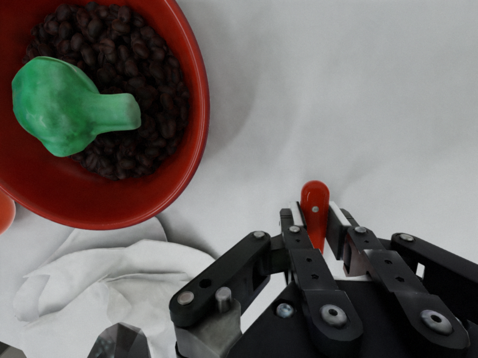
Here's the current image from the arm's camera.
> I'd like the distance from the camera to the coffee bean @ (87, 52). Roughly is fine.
15 cm.
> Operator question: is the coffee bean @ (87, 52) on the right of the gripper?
No.
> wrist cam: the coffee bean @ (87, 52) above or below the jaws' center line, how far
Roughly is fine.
10 cm up.
